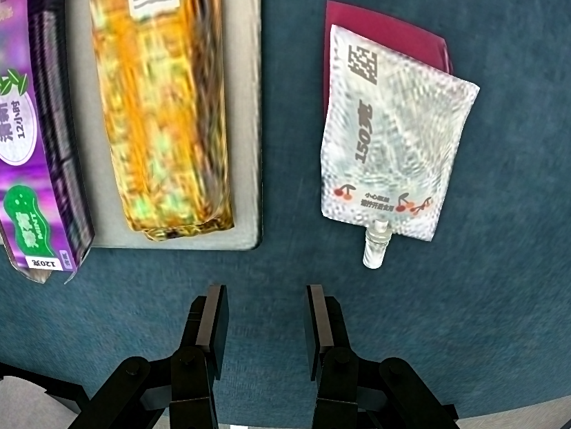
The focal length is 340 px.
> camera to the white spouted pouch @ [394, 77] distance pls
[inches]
6.2 in.
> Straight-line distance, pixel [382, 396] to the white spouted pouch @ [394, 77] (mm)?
145 mm.
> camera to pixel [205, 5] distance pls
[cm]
13.0 cm.
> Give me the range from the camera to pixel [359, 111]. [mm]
169 mm.
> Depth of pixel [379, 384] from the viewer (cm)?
10.0 cm.
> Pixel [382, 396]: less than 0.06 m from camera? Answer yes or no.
No.
